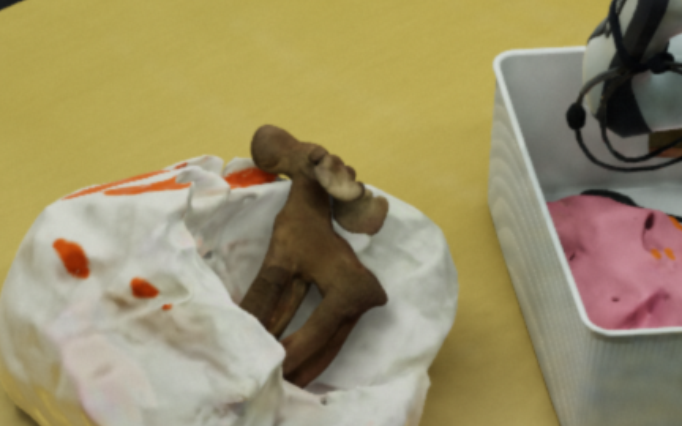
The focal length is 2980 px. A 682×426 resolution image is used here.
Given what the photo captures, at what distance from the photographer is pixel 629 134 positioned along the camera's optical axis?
2.428 meters

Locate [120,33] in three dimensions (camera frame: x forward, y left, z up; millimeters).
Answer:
(2872, 212, 172)

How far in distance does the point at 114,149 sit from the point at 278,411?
48.0 cm

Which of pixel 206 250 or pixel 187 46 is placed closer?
pixel 206 250

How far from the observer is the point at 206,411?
7.501ft

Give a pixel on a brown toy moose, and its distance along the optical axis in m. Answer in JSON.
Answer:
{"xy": [291, 275], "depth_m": 2.414}

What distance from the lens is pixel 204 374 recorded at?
2.287m

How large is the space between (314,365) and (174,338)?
0.550 ft

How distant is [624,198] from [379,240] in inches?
13.35

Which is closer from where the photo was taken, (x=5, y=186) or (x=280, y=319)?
(x=280, y=319)

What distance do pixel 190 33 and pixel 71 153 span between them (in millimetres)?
221

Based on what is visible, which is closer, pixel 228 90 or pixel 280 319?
pixel 280 319

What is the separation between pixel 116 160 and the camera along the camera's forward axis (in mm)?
2720

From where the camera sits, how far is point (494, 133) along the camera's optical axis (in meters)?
2.635

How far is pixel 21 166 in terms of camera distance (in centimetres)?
270.3

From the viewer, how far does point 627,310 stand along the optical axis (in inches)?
100.46

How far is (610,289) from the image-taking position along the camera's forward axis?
2574 millimetres

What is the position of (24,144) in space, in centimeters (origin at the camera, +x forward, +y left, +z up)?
(272.9, 28.9, 6.3)
